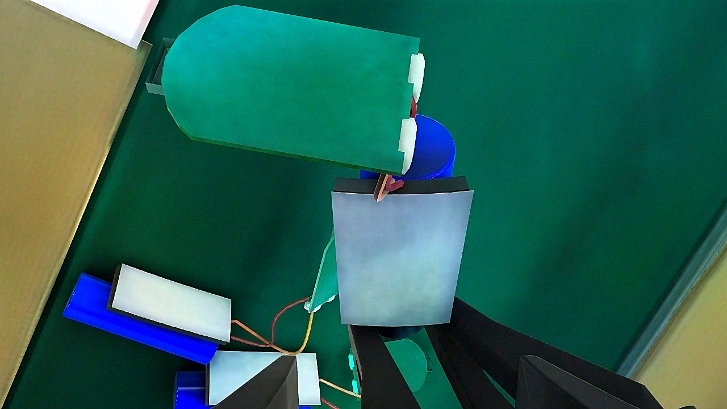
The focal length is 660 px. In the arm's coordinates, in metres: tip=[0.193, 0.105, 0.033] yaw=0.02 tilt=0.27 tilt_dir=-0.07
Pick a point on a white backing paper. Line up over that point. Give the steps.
White backing paper: at (209, 309)
Where the gripper would land: (358, 292)
Gap right in the image ≈ -0.033 m
Gap up in the image ≈ -0.081 m
Image right, in the arm's axes = (cos(yaw), sin(yaw)) = (cos(0.02), sin(0.02)) = (1.000, 0.020)
Image up, in the arm's axes = (-sin(yaw), cos(yaw)) = (-0.020, 1.000)
Move = gap right × image right + gap up × image up = -0.033 × (1.000, 0.020) + (-0.081) × (-0.020, 1.000) = (-0.031, -0.082) m
New position = tip + move = (0.193, 0.105) + (-0.031, -0.082) = (0.162, 0.023) m
Distance to move = √((-0.031)² + (-0.082)²) = 0.088 m
Lined up before the move (within 0.02 m)? 0.088 ≥ 0.02, so no
